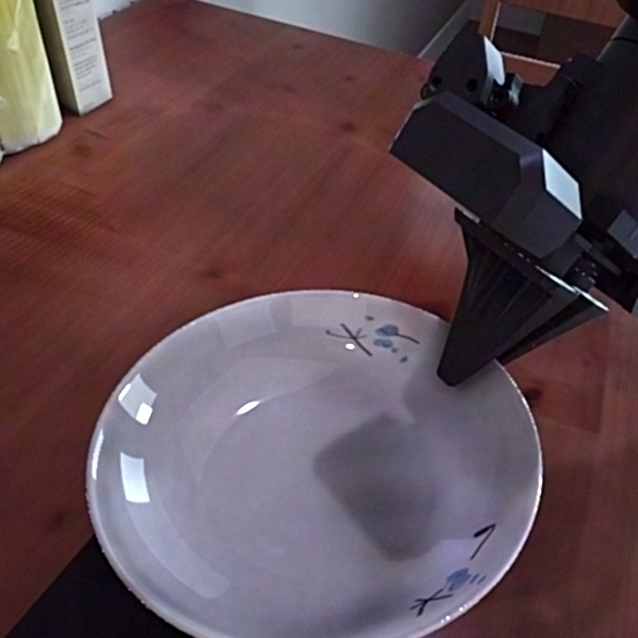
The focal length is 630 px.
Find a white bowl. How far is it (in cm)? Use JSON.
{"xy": [231, 529], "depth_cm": 25.8}
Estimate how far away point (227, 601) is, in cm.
23.1
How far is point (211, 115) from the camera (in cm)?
71.7
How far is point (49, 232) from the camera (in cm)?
54.6
